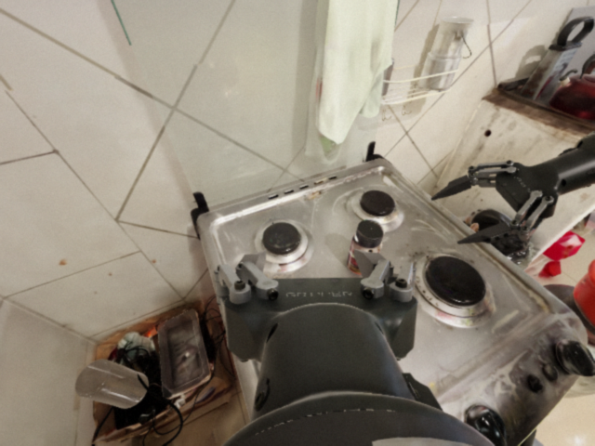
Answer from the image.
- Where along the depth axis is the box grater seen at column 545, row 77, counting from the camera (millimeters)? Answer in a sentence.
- Relative to the camera, the box grater seen at column 545, row 77 sits at a depth of 840 mm.
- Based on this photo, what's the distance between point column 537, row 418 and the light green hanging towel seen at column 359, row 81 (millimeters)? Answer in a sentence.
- A straight line from point column 537, row 418 to the light green hanging towel seen at column 359, row 81 would be 619 mm long.
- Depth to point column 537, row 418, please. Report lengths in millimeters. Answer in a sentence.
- Point column 537, row 418 lies at roughly 327 mm from the camera.
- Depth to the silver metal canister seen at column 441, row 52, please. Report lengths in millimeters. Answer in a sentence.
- From the lens, the silver metal canister seen at column 441, row 52 is about 638 mm away.
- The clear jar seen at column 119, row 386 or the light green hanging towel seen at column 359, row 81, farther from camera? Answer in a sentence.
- In this photo, of the clear jar seen at column 119, row 386 and the light green hanging towel seen at column 359, row 81, the more distant one is the clear jar.
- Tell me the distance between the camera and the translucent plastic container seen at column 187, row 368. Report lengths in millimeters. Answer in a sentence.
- From the lens, the translucent plastic container seen at column 187, row 368 is about 886 mm away.
